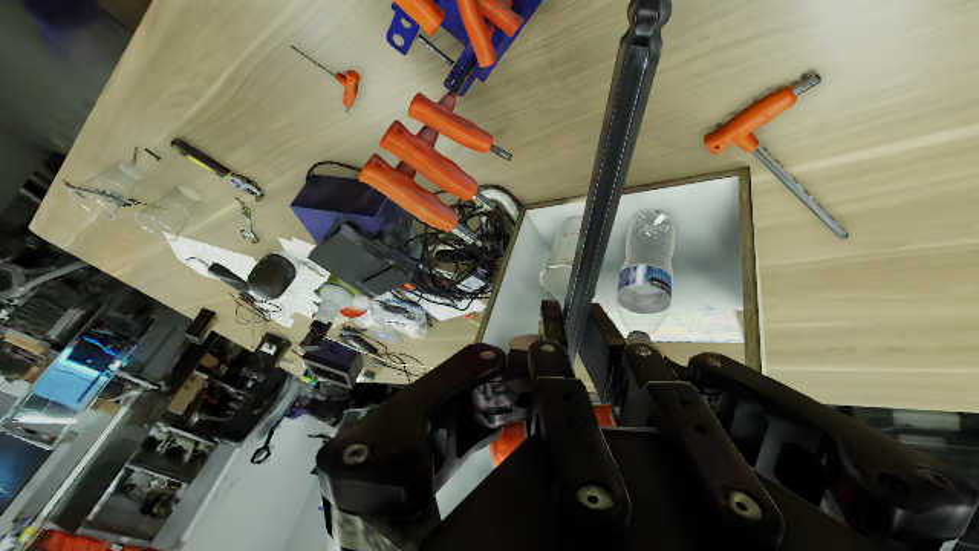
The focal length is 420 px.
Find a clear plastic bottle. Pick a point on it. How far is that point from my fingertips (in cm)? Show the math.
Where the fingertips would meet: at (568, 323), depth ≈ 17.2 cm
Clear plastic bottle: at (649, 250), depth ≈ 54.2 cm
Forward = object depth - fingertip depth = 54.2 - 17.2 = 37.0 cm
Right of the fingertips ≈ 17.3 cm
Down from the fingertips ≈ -5.2 cm
Total distance = √(forward² + right² + down²) = √(37.0² + 17.3² + (-5.2)²) = 41.2 cm
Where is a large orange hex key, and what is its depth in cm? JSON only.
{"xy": [719, 140], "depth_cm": 46.9}
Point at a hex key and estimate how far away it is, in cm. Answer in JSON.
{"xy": [467, 135], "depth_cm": 34.5}
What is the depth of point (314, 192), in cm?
74.1
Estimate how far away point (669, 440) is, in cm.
8.9
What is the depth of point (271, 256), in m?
1.068
